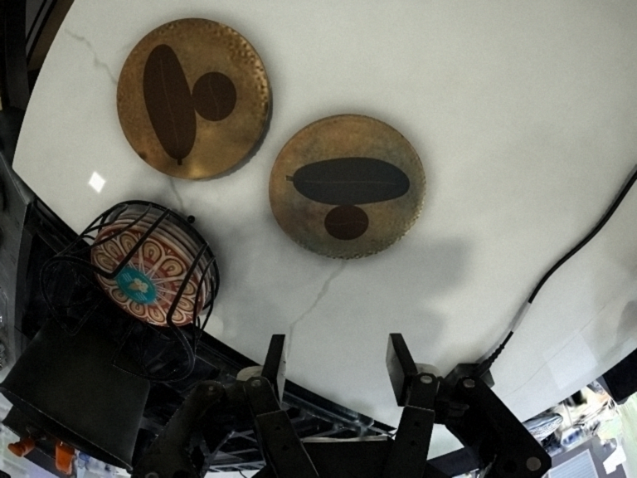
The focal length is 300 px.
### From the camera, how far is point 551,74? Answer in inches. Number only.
5.5

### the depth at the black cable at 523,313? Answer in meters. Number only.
0.250

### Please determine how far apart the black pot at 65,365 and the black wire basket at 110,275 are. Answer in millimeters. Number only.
163

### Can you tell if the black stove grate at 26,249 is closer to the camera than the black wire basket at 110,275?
No.

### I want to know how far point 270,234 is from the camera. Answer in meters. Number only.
0.213

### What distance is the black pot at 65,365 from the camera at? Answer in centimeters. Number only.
19.0

